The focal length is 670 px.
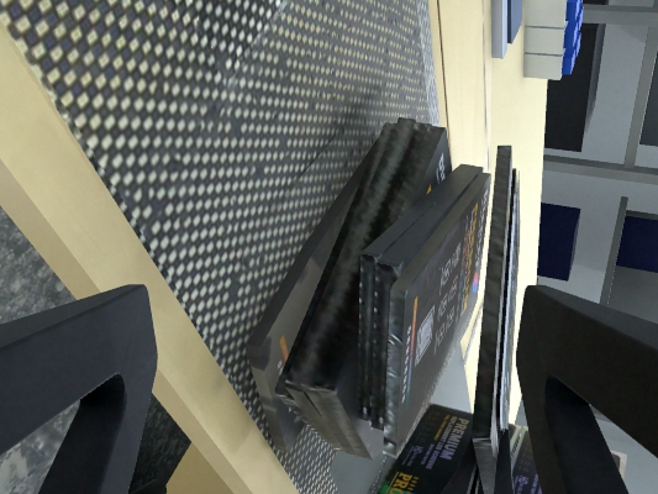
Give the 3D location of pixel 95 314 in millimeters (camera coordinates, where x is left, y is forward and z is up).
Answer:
(28, 80, -8)

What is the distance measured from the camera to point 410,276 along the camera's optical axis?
30.4 cm

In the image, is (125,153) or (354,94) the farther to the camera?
(354,94)

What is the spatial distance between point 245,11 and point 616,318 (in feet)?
0.806

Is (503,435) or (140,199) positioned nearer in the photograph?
(140,199)

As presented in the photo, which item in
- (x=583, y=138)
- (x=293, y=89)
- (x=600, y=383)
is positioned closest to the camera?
(x=600, y=383)

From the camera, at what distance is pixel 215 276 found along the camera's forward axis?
0.982 feet

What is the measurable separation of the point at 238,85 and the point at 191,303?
3.75 inches

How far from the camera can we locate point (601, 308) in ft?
0.257

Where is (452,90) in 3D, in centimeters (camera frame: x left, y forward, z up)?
(-11.1, 59.8, 14.0)

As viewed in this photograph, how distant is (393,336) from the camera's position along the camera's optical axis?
0.303m

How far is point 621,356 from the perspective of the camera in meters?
0.065

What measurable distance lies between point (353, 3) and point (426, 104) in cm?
17.2

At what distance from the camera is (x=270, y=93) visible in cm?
31.4

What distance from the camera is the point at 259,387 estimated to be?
0.350 meters

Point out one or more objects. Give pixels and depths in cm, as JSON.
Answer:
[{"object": "dark grey packet", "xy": [443, 259], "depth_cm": 35.1}]

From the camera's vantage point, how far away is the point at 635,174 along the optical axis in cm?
162.3

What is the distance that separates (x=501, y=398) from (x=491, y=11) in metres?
0.483
